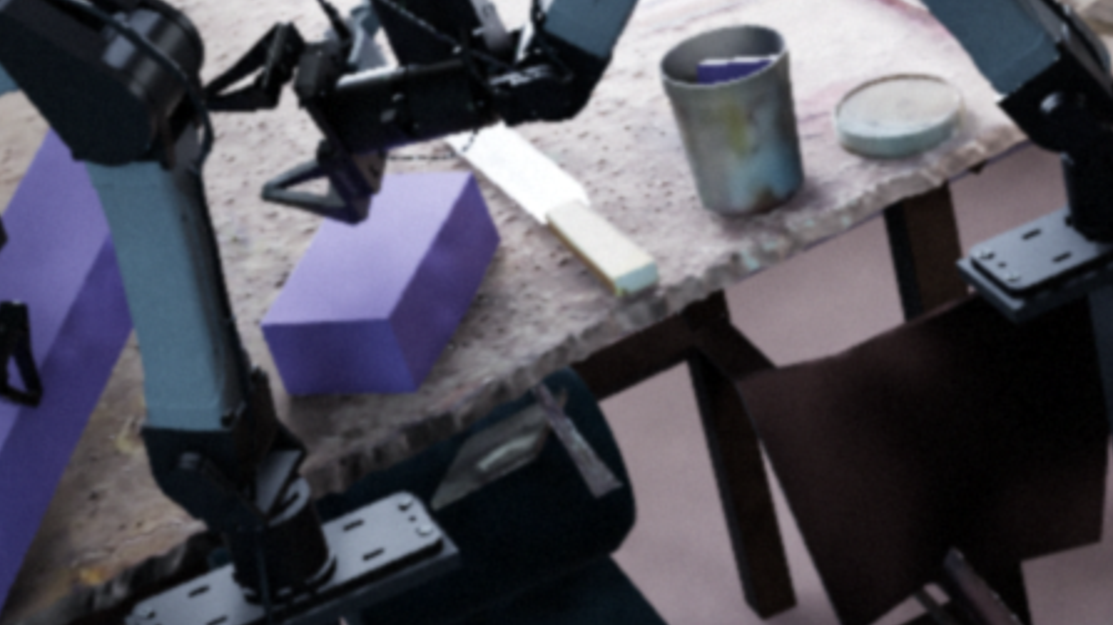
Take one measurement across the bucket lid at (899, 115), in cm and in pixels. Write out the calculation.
Actual size ≈ 10.0 cm
Edges: (831, 115), (965, 115)
Size in the image = 965 - 831 = 134 px
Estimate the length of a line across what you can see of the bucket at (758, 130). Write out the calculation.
Actual size ≈ 14.5 cm
Edges: (716, 27), (754, 216)
Size in the image = √((754 - 716)² + (216 - 27)²) = 193 px
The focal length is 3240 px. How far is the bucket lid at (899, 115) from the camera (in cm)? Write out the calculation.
Distance = focal length × actual size / size in the image = 3240 × 10.0 / 134 = 241.8 cm
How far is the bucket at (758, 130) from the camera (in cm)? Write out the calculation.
Distance = focal length × actual size / size in the image = 3240 × 14.5 / 193 = 243.4 cm
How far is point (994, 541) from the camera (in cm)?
256.6
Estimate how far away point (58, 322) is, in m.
2.21
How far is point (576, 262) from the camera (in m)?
2.37
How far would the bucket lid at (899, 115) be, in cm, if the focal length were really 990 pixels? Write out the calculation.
Distance = focal length × actual size / size in the image = 990 × 10.0 / 134 = 73.9 cm
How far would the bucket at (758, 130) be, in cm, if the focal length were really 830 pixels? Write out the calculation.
Distance = focal length × actual size / size in the image = 830 × 14.5 / 193 = 62.4 cm
